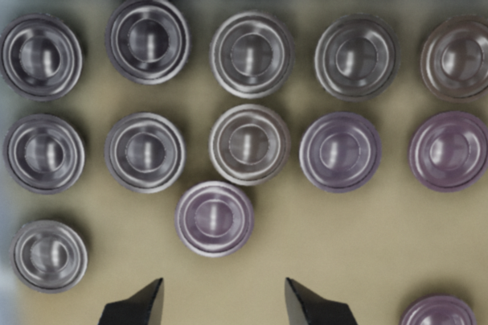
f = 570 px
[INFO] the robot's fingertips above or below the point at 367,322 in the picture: Above.
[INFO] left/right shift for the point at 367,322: Right 2.6 inches.
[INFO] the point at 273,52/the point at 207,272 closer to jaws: The point at 207,272.
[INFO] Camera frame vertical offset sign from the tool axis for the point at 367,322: Down.
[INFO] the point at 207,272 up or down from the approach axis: Down.
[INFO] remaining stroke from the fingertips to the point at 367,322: 2.1 inches.
